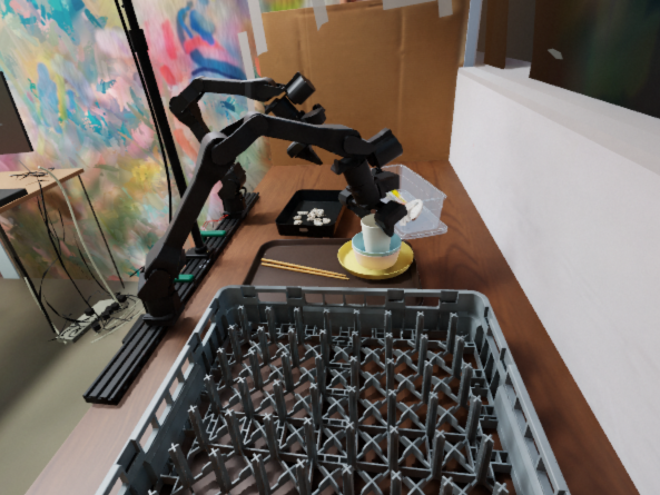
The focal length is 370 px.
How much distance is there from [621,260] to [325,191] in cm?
89.3

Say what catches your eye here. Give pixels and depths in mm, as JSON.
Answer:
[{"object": "yellow plate", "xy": [404, 254], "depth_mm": 953}, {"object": "grey dishwasher rack", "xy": [474, 319], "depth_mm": 673}, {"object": "black tray", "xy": [312, 203], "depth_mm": 1287}]

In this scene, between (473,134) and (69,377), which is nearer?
(473,134)

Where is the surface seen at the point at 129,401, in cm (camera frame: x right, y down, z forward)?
(-34.6, 26.3, 61.3)

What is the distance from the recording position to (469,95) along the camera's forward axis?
125.1cm

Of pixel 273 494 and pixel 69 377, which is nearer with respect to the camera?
pixel 273 494

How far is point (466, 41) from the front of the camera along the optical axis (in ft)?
4.441

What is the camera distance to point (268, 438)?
492 mm

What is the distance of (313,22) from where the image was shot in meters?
1.372

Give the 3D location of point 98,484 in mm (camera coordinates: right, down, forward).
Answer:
(-324, 329, 498)

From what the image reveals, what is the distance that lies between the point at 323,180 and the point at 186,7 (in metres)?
0.914

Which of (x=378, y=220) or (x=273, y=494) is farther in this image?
(x=378, y=220)

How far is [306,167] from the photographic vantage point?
1.650 meters

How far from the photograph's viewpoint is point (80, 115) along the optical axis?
5.721 ft

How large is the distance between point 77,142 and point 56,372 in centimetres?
115.6

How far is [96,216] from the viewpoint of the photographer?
2.057 metres

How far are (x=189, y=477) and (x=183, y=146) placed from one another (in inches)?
63.30

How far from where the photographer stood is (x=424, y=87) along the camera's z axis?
4.769 ft
